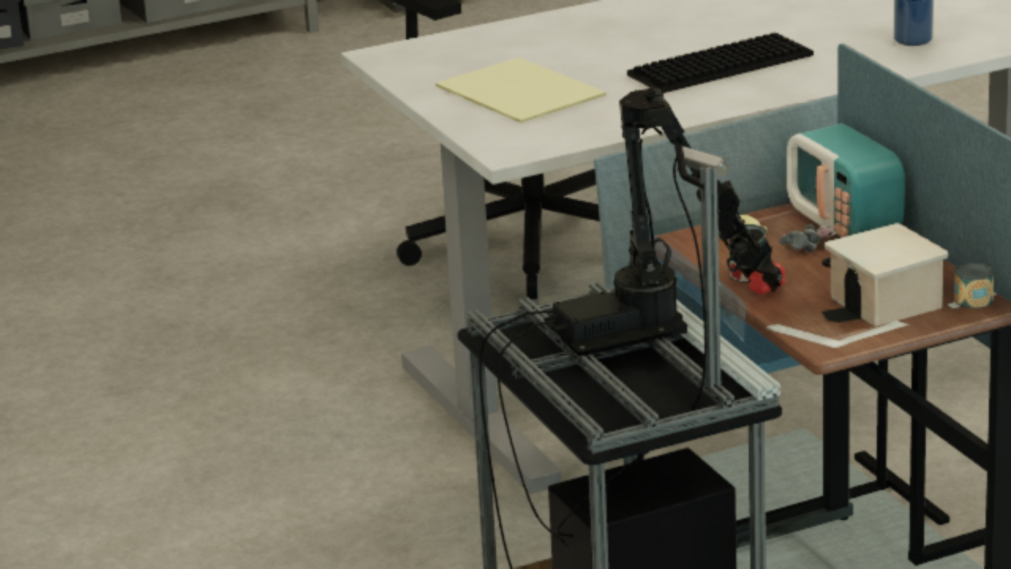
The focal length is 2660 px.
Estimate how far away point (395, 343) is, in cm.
588.6
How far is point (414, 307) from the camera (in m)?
6.052
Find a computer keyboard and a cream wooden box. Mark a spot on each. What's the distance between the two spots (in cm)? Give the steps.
Computer keyboard: pixel (683, 65), depth ≈ 526.7 cm
Cream wooden box: pixel (868, 286), depth ≈ 432.5 cm
Offset in the image plane ≈ 49.7 cm
Depth offset = 526.7 - 432.5 = 94.2 cm
Total distance = √(offset in the image plane² + depth offset²) = √(49.7² + 94.2²) = 106.5 cm
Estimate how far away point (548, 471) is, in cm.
524.6
